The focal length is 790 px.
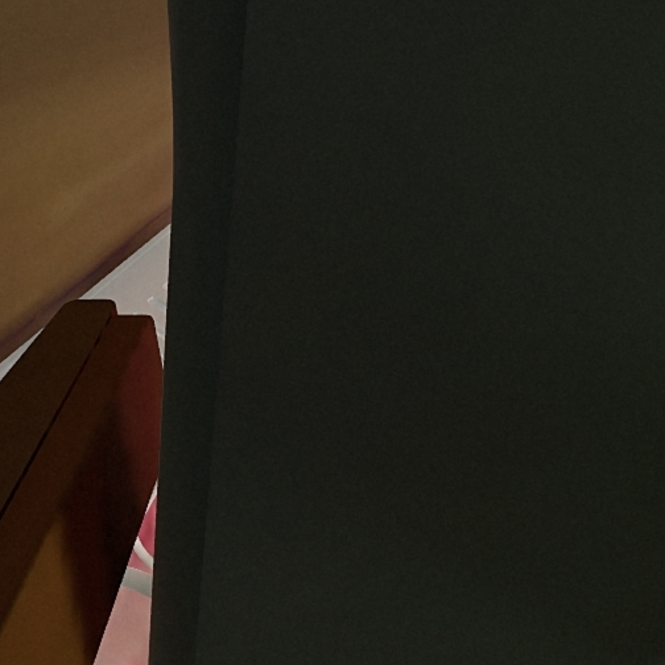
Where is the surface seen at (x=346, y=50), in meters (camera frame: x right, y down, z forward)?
(0.001, -0.011, 0.031)

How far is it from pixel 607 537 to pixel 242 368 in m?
0.02

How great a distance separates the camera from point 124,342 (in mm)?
60

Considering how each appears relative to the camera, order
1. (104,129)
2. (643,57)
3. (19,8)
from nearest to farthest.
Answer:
(643,57) < (19,8) < (104,129)

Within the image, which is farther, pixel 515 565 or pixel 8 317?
pixel 8 317

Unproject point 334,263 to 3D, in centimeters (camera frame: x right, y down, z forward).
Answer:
(0.0, -0.3, 3.5)

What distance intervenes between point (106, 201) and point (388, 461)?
160 millimetres

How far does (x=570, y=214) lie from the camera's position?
33 millimetres

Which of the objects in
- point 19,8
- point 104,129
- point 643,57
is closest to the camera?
point 643,57

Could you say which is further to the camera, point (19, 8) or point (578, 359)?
point (19, 8)

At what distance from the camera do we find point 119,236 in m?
0.21

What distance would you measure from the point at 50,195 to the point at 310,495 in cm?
12.9

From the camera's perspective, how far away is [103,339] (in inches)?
2.39

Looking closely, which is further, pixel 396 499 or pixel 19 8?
pixel 19 8

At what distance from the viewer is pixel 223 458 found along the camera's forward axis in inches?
1.57

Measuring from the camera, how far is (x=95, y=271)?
20.8 centimetres

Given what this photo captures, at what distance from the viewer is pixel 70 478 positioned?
0.156 feet

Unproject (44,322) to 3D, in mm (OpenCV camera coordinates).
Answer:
(-69, -2, 192)

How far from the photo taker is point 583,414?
0.04 meters

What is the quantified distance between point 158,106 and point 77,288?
51 mm

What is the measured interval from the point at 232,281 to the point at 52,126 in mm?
115

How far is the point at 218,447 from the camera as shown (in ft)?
0.13
